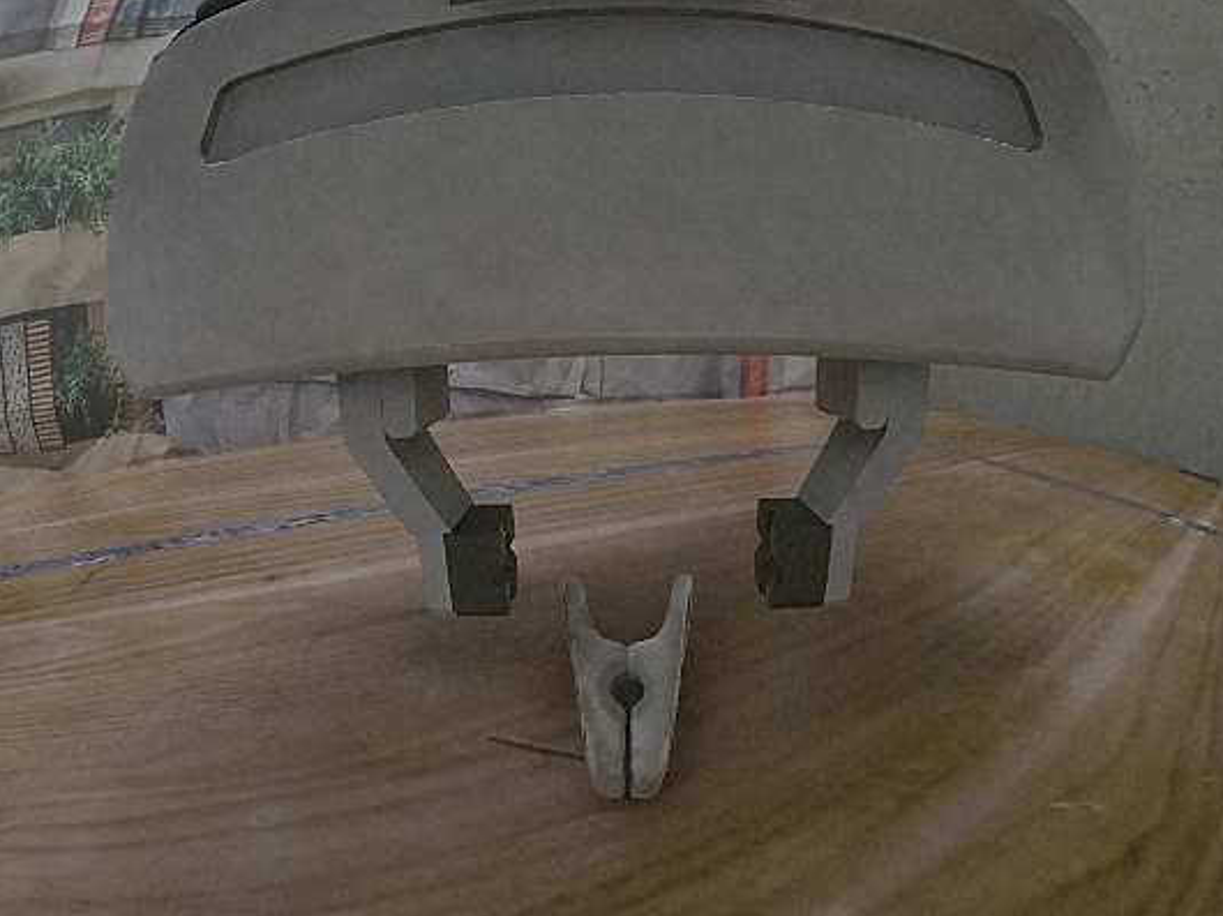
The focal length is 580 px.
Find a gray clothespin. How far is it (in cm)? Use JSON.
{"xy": [642, 707], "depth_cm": 10.5}
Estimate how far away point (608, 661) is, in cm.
11.9
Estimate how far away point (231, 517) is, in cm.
27.0
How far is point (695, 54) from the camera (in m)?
0.067
